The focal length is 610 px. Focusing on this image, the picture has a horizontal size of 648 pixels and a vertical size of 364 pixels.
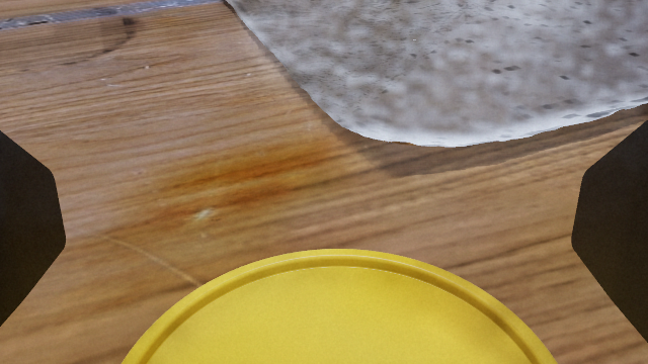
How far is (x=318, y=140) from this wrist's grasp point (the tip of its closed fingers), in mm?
156

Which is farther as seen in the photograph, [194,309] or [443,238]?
[443,238]

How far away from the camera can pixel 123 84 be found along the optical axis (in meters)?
0.288

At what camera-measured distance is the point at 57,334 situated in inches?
6.33

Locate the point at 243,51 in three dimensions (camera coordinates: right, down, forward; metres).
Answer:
(-0.042, -0.068, 0.318)

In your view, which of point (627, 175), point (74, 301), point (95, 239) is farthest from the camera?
point (95, 239)

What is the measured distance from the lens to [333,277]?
114mm

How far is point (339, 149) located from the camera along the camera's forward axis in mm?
235

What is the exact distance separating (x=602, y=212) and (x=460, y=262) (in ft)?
0.341

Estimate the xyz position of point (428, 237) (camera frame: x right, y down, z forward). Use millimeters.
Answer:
(33, 17, 190)

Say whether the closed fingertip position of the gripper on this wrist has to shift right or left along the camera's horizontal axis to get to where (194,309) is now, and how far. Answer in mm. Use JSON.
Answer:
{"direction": "left", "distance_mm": 22}

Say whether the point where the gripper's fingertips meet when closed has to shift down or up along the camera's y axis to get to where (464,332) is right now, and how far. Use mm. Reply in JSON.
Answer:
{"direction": "down", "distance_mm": 22}

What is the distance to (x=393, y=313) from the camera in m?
0.106

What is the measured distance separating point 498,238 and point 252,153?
0.097 meters

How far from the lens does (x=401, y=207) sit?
8.00 inches

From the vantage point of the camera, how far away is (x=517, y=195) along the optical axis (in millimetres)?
207

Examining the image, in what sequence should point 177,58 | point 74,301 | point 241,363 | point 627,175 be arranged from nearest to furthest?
point 627,175 < point 241,363 < point 74,301 < point 177,58

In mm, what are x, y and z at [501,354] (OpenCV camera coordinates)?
(28, 28, 98)

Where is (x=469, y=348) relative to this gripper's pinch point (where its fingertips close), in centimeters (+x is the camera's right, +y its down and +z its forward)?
(2.4, 2.4, 1.3)

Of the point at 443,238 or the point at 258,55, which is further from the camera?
the point at 258,55

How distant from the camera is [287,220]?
0.199 metres

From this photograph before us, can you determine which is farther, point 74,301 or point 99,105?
point 99,105

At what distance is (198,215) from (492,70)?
6.31 inches

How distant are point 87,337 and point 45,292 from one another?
0.079 ft

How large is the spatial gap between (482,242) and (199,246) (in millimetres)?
87

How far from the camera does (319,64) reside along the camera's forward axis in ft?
0.953

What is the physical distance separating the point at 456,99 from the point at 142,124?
133 millimetres
